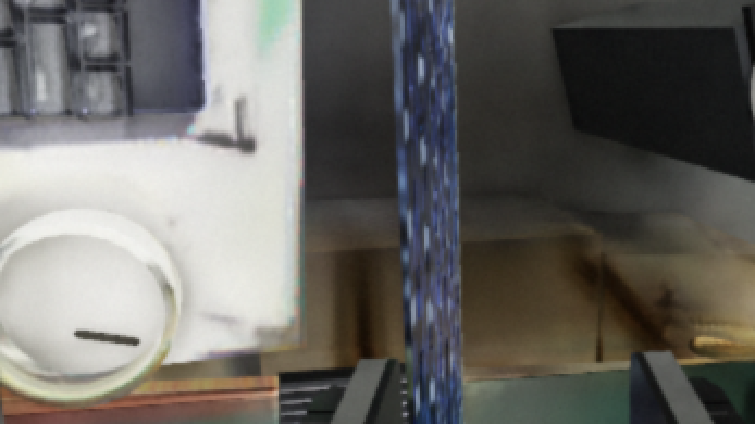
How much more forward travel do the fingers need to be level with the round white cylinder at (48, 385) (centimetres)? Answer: 20.3 cm.
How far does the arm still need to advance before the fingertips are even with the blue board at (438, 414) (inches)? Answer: 2.8 in.
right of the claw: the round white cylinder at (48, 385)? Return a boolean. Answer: False
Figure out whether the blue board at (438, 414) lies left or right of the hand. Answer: Left.
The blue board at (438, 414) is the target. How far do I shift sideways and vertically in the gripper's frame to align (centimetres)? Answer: Left 1.9 cm / down 3.3 cm.
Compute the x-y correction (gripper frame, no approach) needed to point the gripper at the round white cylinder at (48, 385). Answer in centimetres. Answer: Left 19.7 cm / down 8.2 cm.
